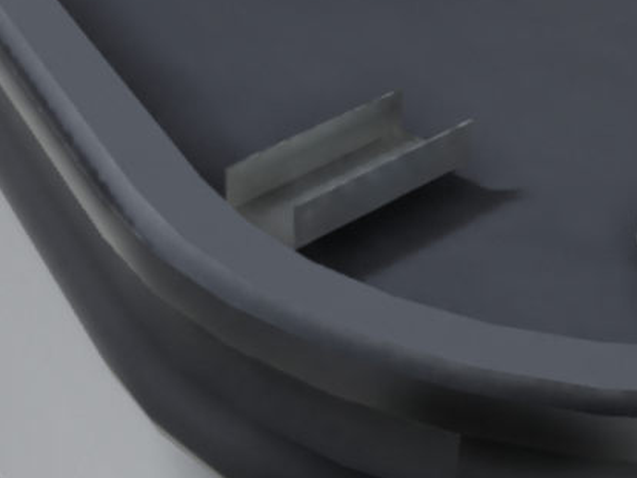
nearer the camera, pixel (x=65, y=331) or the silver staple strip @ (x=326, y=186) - Pixel (x=65, y=331)
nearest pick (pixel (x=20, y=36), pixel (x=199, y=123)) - Pixel (x=20, y=36)
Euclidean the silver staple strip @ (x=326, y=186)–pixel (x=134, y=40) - 58 mm
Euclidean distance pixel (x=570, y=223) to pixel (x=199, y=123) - 54 mm
